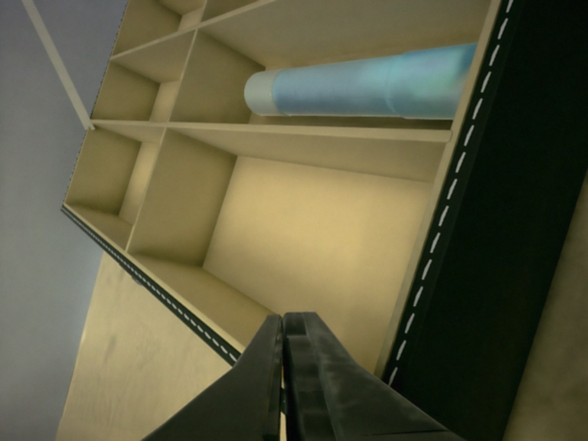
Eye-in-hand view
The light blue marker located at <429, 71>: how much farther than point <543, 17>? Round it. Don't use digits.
four centimetres
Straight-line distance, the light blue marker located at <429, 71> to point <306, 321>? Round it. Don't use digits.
eight centimetres
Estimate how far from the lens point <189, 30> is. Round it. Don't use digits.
twenty-three centimetres
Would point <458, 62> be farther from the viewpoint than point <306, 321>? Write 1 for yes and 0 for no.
1
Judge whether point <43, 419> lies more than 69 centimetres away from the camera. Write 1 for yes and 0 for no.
0
